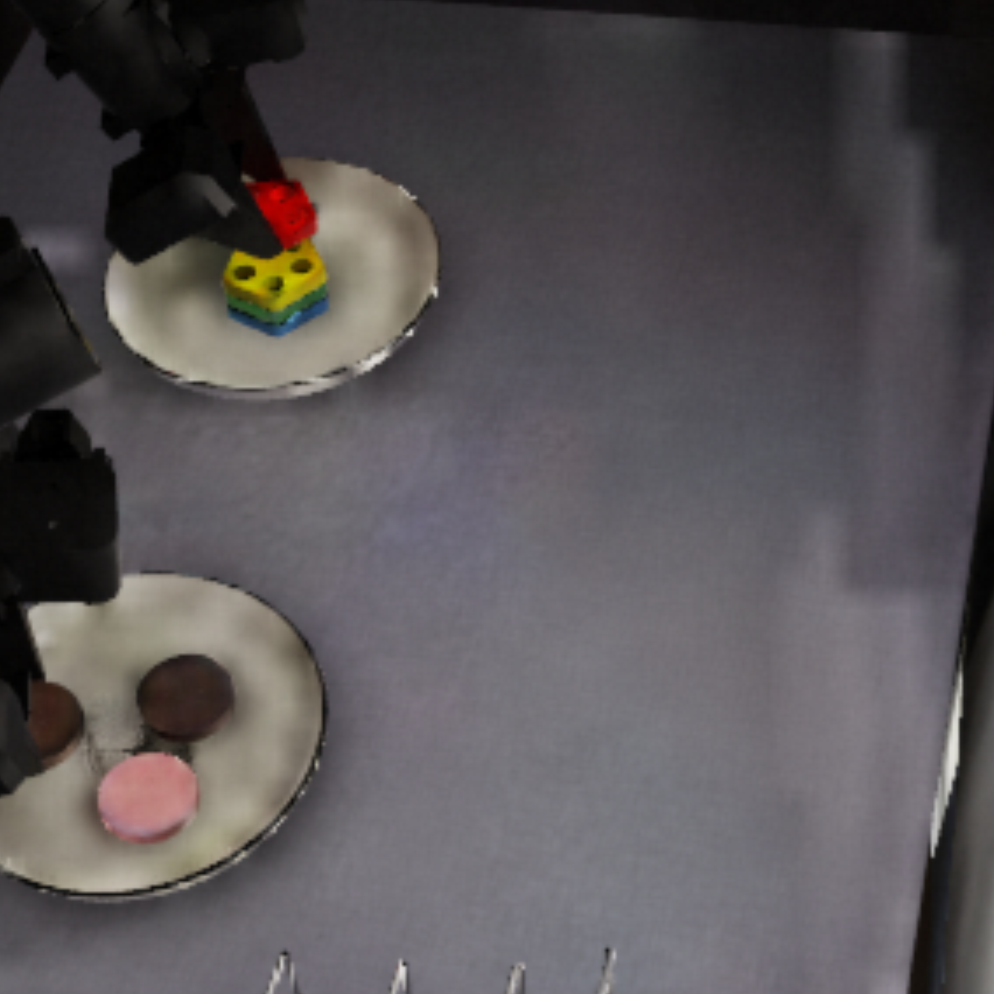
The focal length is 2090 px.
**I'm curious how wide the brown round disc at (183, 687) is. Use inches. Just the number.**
1.8

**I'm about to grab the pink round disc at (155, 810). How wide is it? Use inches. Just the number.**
1.8

